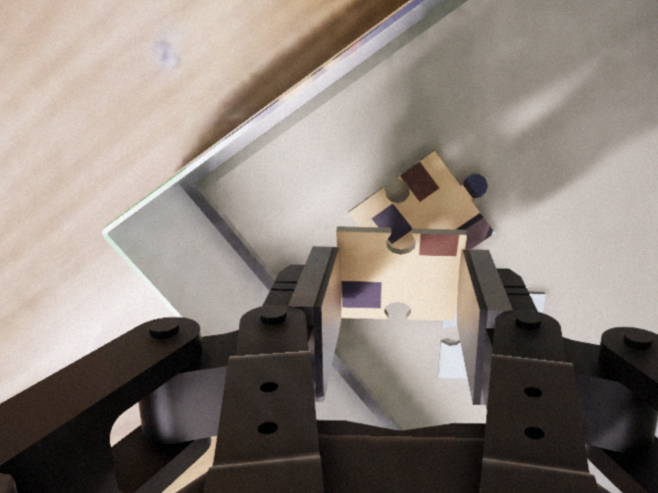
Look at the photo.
In camera coordinates, the spot at pixel (x=568, y=235) has a depth of 185 mm.
Relative to the camera, the spot at pixel (x=495, y=102) sits at a depth of 173 mm.
From the lens, the spot at pixel (x=161, y=117) is about 193 mm away.
The distance from the camera to the spot at pixel (x=431, y=375) is 207 mm.
The distance from the camera to the spot at pixel (x=167, y=203) is 184 mm.
The vector from the spot at pixel (x=568, y=235) to the spot at pixel (x=93, y=211) has a length of 150 mm.
The camera sees the spot at pixel (x=93, y=211) at a depth of 206 mm.
